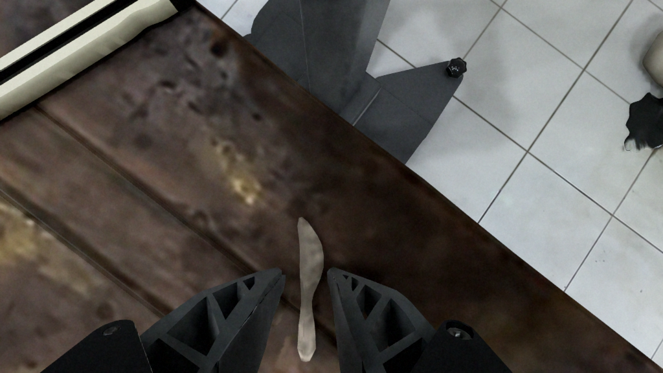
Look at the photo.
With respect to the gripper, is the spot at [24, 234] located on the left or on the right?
left

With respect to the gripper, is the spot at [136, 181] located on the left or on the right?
left

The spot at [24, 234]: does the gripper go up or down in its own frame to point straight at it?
up

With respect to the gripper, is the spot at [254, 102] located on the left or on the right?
left

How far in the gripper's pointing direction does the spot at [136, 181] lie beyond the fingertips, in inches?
approximately 0.5 inches

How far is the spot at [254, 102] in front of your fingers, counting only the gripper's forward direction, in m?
approximately 0.020 meters

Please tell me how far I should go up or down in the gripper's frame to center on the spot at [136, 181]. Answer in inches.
up 1.8 inches

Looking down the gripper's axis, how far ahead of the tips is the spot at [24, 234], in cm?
approximately 0.8 centimeters

